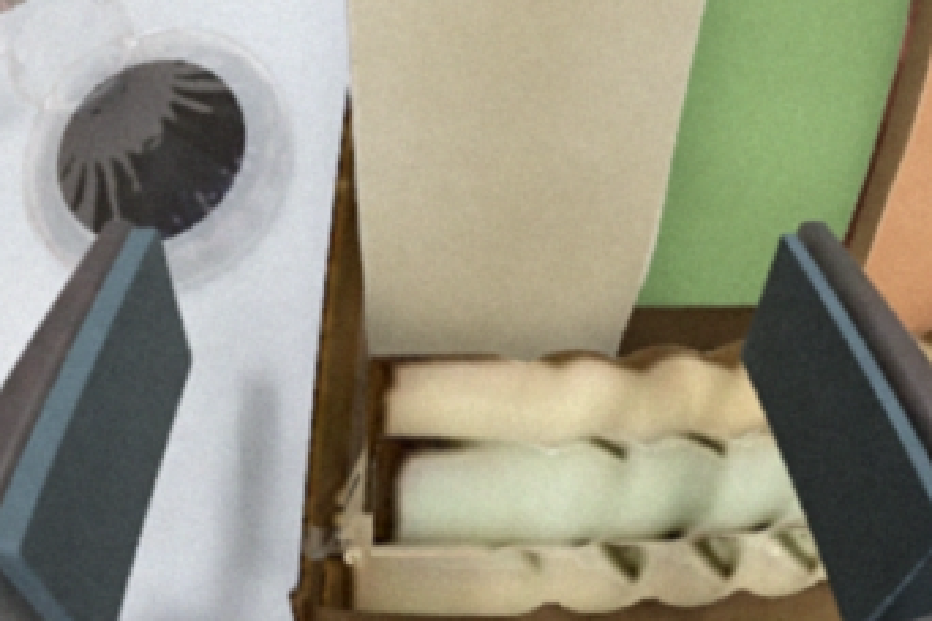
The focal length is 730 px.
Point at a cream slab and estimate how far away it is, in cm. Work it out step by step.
Position in the image: (513, 164)
Endpoints: (351, 118), (677, 118)
Size in the image = 677 - 351 = 326 px
True size: about 4.9 cm
Distance = focal length * true size / size in the image = 730 * 4.9 / 326 = 11.0 cm
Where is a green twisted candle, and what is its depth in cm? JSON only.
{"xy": [524, 494], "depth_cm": 11.2}
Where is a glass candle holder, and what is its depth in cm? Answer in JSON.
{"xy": [194, 181], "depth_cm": 16.7}
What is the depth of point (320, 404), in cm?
12.3
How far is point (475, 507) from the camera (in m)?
0.109
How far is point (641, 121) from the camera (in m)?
0.106
